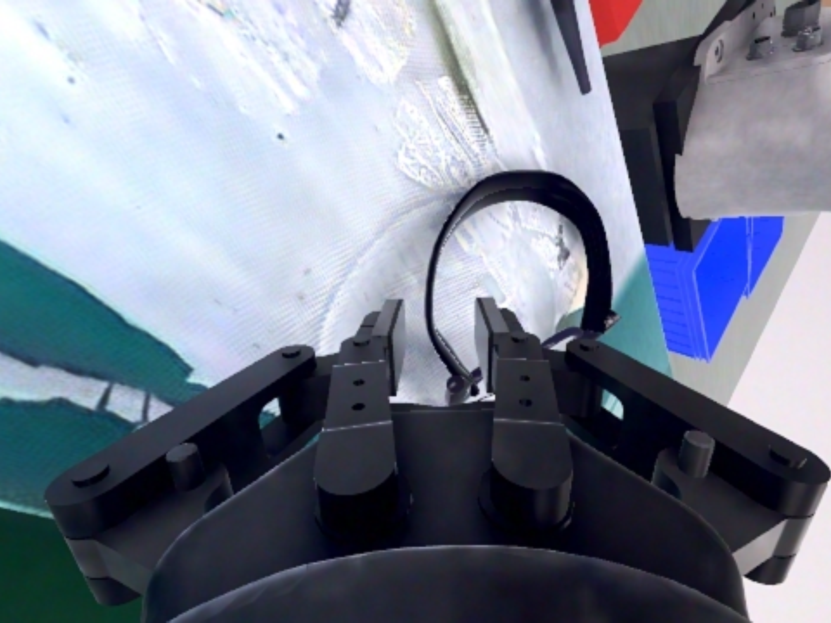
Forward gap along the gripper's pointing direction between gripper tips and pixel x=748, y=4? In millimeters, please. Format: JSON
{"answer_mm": 276}
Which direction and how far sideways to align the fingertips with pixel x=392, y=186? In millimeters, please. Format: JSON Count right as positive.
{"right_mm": -21}
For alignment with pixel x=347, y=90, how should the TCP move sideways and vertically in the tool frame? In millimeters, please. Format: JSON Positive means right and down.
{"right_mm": -36, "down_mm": -86}
